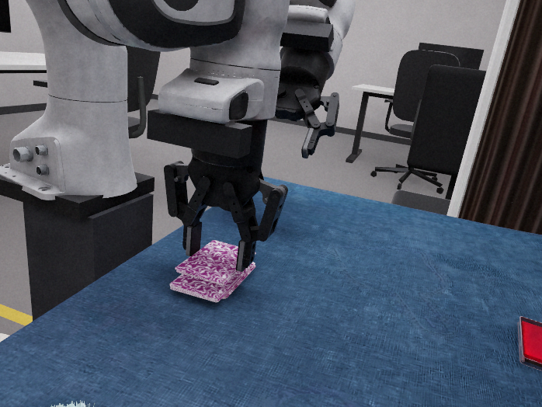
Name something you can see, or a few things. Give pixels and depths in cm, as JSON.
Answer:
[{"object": "pink cards", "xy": [221, 269], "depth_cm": 47.1}]

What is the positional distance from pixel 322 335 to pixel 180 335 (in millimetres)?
138

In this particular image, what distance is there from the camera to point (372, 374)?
0.379 meters

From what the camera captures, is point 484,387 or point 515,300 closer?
point 484,387

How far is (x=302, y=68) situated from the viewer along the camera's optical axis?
605mm

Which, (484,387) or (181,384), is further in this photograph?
(484,387)

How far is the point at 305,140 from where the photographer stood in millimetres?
576

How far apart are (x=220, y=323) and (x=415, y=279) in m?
0.278

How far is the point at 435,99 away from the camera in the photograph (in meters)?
1.607

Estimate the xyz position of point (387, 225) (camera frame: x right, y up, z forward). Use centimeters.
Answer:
(20.1, -3.8, 73.6)

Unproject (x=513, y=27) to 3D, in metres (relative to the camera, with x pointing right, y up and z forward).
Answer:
(0.485, 0.352, 0.855)

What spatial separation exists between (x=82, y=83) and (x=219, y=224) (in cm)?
27.4

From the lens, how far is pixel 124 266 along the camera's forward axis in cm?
50.2

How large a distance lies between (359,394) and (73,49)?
0.544m

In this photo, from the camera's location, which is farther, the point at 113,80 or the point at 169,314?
the point at 113,80

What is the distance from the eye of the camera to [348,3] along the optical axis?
26.39 inches

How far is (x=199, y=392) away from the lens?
33.6 cm

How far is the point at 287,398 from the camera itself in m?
0.342
